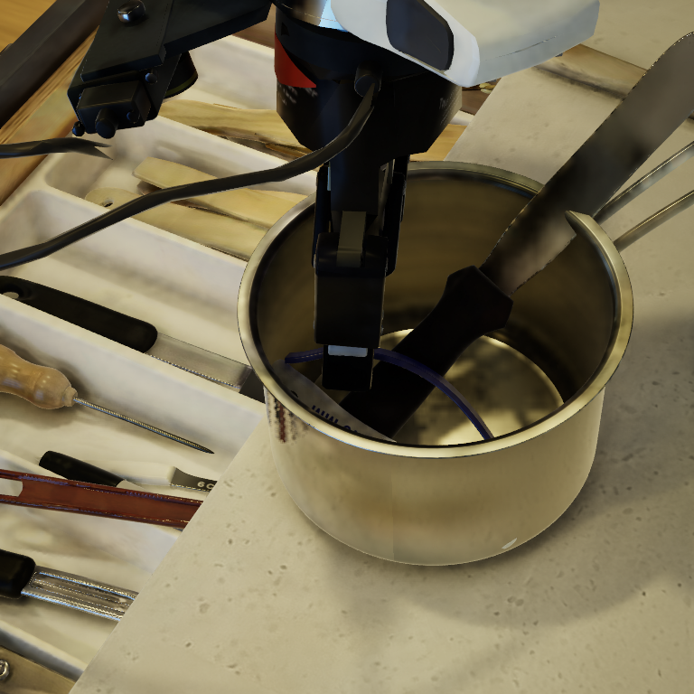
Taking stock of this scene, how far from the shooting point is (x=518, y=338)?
2.596ft

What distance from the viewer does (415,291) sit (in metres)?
0.796

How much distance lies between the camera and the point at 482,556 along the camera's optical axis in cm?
70.3

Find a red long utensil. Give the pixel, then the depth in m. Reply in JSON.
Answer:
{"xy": [150, 510], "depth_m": 0.871}

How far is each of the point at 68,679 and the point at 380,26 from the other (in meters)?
0.415

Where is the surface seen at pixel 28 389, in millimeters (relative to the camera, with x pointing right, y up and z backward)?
(-197, -26, -968)

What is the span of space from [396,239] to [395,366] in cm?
9.7

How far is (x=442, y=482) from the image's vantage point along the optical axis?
65.4 cm

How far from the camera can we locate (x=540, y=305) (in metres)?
0.770

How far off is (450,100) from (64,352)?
44.1 cm

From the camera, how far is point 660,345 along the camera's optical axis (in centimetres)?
79.5

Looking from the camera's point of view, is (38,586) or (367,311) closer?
(367,311)

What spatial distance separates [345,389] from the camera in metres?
0.687

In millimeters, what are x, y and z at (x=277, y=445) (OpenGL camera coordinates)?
(-31, -45, -713)

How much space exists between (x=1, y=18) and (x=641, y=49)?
1695 millimetres

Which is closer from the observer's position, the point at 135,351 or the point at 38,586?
the point at 38,586

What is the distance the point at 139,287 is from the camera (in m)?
1.045

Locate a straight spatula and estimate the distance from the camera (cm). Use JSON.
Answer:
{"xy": [520, 245], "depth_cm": 71.8}

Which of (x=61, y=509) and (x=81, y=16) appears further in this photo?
(x=81, y=16)
